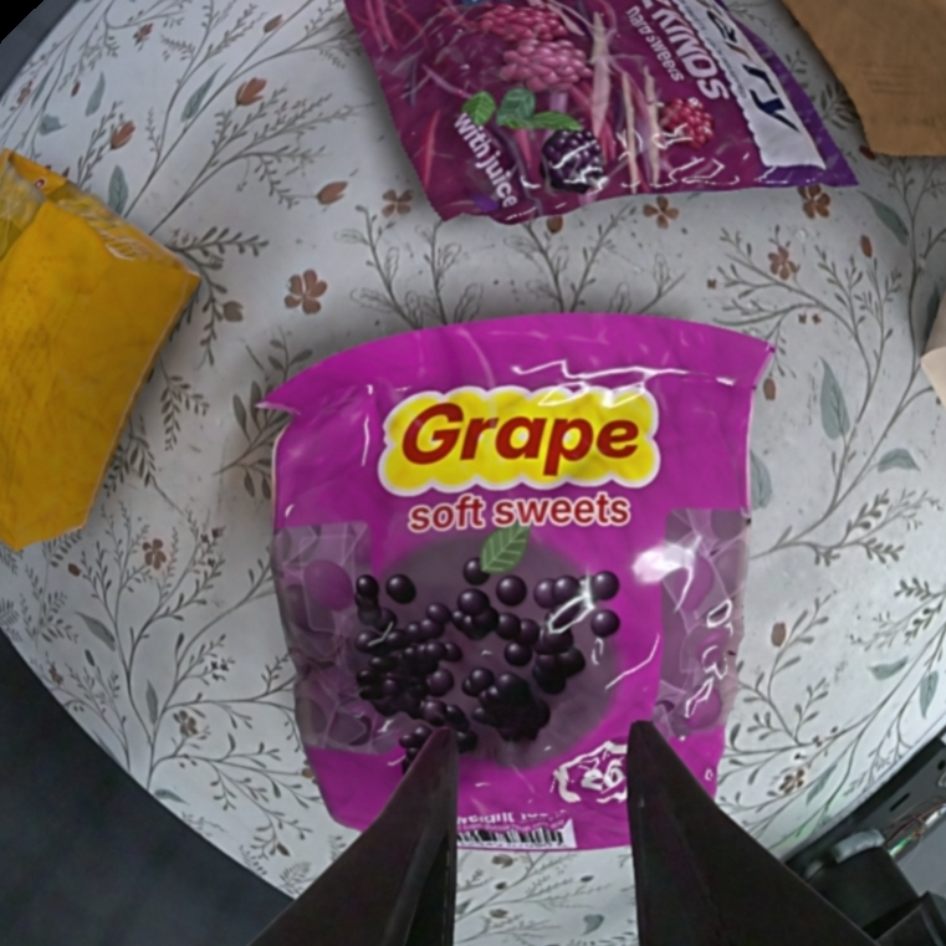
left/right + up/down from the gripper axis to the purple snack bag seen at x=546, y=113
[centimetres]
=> right 0.2 cm, then up 14.4 cm
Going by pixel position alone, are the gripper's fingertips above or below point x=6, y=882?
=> above
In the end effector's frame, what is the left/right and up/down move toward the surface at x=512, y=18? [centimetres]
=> left 0.9 cm, then up 18.7 cm
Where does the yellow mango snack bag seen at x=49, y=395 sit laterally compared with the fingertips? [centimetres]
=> left 15.9 cm
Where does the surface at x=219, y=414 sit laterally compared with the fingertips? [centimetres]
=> left 12.2 cm
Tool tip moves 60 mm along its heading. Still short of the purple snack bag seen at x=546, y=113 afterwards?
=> yes
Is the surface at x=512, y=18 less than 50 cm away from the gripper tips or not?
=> yes
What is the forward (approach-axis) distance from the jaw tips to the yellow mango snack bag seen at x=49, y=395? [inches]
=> 1.9 in
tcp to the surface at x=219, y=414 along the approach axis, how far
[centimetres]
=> 9.9 cm
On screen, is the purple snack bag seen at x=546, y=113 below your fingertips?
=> no
